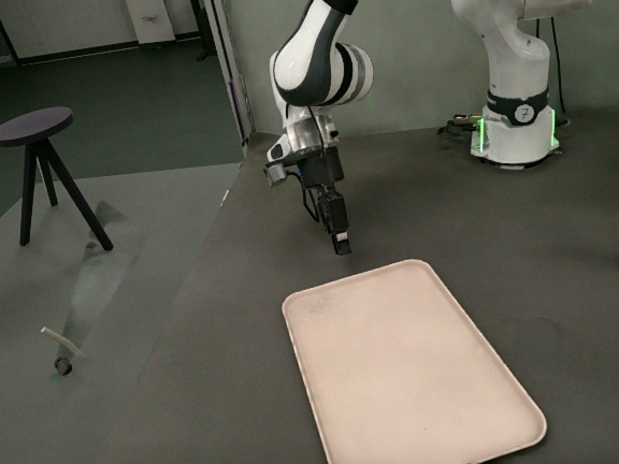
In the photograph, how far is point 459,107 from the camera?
131.6 cm

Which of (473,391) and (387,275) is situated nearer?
(473,391)

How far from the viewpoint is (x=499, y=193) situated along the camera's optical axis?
104.7 cm

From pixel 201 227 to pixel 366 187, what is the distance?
1.542m

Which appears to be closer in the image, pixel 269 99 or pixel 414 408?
pixel 414 408

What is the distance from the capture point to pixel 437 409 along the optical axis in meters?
0.664

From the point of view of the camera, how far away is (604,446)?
0.594m

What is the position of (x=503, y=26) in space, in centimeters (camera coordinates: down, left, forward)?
(-38.6, -36.3, 96.1)

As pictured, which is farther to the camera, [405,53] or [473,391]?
[405,53]

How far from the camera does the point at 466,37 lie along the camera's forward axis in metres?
1.213

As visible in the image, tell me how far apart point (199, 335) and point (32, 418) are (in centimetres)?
123.1

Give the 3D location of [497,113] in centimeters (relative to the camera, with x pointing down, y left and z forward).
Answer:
(-24.8, -39.1, 107.1)

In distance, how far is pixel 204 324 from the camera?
2.874 ft

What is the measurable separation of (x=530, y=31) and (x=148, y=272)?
1789 millimetres

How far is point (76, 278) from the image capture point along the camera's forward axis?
234.9 centimetres

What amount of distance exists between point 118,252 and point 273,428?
78.76 inches

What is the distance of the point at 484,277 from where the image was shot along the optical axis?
2.804 feet

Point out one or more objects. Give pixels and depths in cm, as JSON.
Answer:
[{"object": "tray", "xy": [402, 325], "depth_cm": 79.3}]
